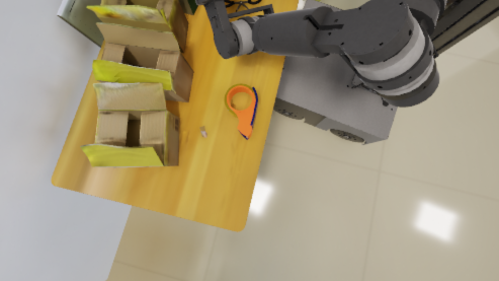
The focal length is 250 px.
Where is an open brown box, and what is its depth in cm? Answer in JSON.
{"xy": [130, 111], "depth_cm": 68.7}
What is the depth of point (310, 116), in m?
1.240
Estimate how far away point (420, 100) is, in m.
0.370
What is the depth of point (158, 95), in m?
0.661
